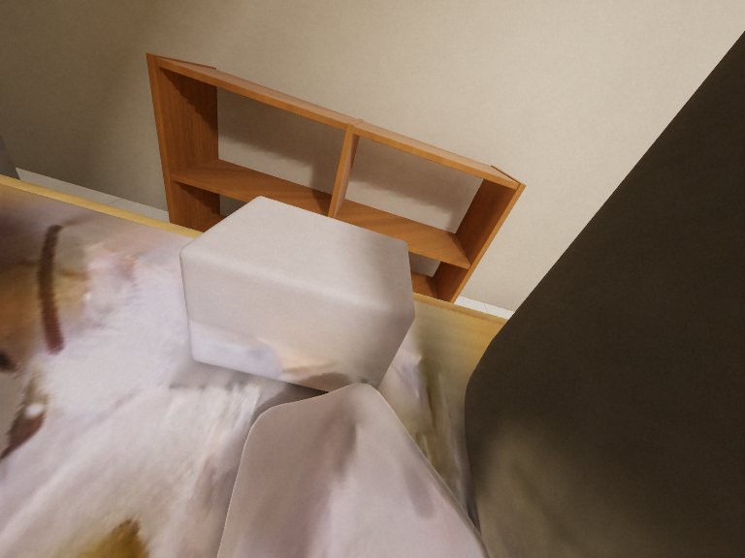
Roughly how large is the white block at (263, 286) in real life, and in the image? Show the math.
Real size ≈ 12.7 cm
Endpoints: (180, 267), (413, 321)
Size in pixels = √((413 − 180)² + (321 − 267)²) = 239 px
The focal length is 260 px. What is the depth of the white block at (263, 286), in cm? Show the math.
Depth = focal length × real size / size in pixels = 260 × 12.7 / 239 = 13.8 cm
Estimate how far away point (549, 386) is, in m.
0.121
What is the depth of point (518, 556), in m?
0.110
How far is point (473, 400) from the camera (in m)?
0.177
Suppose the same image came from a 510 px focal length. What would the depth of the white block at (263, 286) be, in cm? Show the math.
Depth = focal length × real size / size in pixels = 510 × 12.7 / 239 = 27.1 cm
